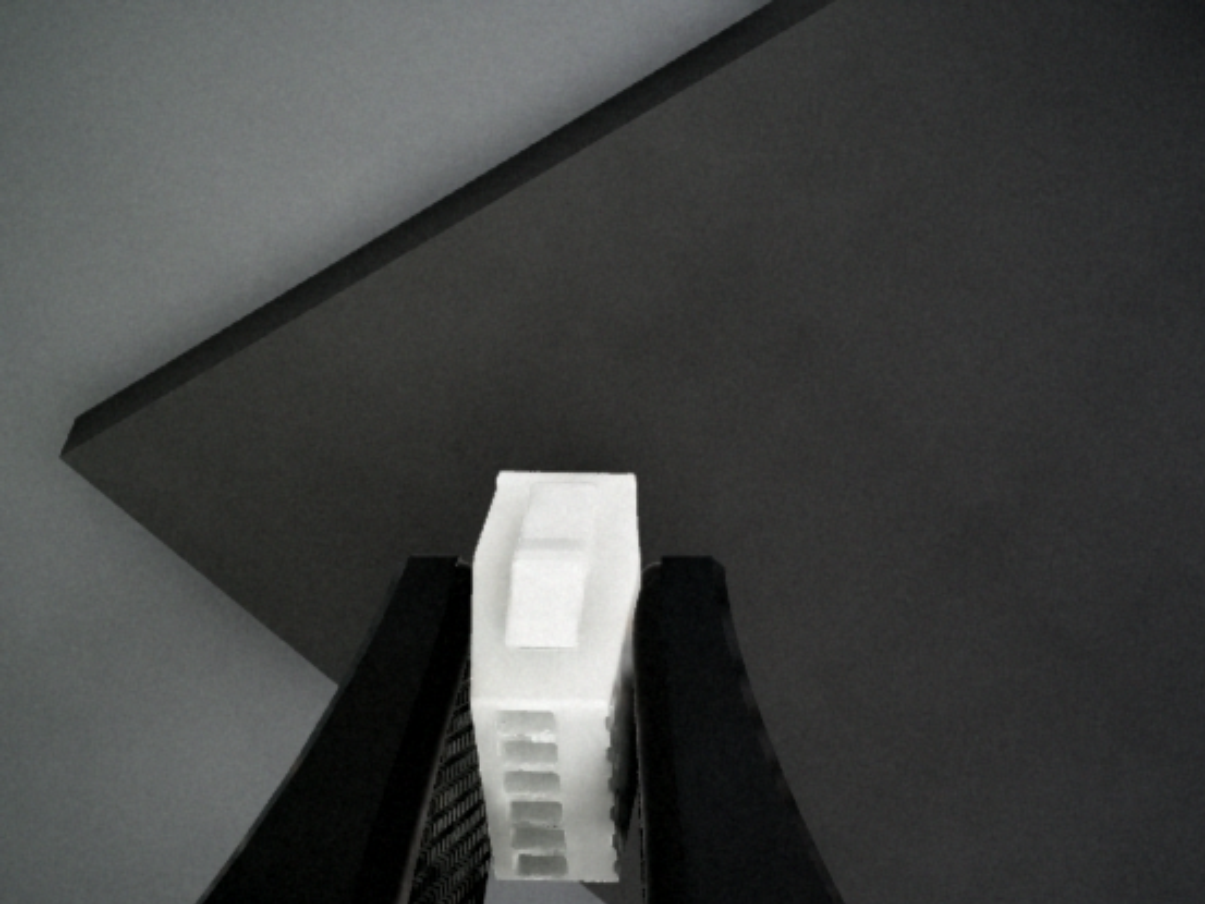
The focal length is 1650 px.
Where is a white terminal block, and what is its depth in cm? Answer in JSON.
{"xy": [565, 624], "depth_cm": 11.7}
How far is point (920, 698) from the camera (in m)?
0.201
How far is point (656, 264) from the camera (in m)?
0.157
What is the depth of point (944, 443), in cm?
17.2
